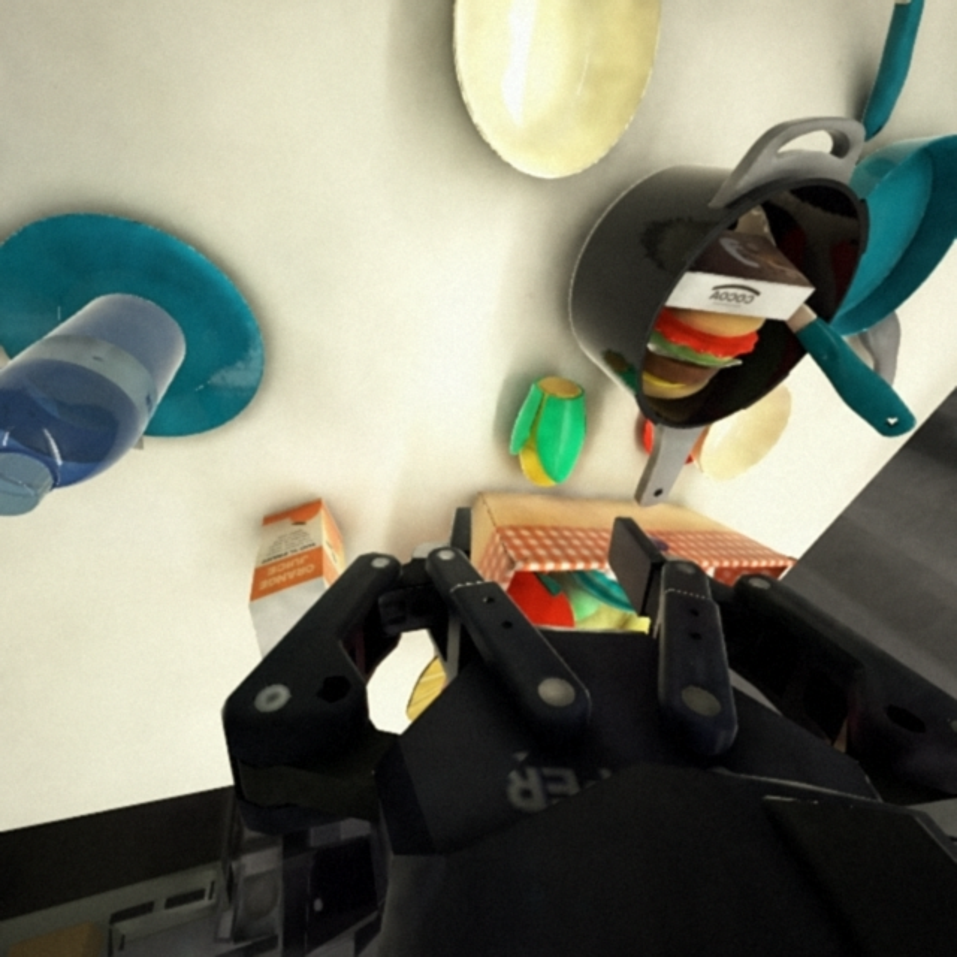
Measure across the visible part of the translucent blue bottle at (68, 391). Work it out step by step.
Real size: about 4.4 cm
Edges: (34, 344), (119, 461)
Size in pixels = sqrt((119 - 34)^2 + (461 - 344)^2) = 145 px
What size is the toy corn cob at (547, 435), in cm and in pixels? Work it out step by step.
Real size: about 7.0 cm
Edges: (530, 479), (570, 380)
Size in pixels = sqrt((570 - 530)^2 + (479 - 380)^2) = 107 px
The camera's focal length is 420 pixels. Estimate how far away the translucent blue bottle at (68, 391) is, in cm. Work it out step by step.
Distance = focal length * real size / size in pixels = 420 * 4.4 / 145 = 12.7 cm
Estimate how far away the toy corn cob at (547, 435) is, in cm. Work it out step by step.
Distance = focal length * real size / size in pixels = 420 * 7.0 / 107 = 27.5 cm
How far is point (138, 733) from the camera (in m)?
0.35
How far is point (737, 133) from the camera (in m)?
0.23
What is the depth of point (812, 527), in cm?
51.9
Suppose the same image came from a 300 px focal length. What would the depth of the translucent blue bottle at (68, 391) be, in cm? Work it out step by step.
Distance = focal length * real size / size in pixels = 300 * 4.4 / 145 = 9.1 cm
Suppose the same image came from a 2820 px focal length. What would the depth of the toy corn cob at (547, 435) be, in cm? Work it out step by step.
Distance = focal length * real size / size in pixels = 2820 * 7.0 / 107 = 184.5 cm
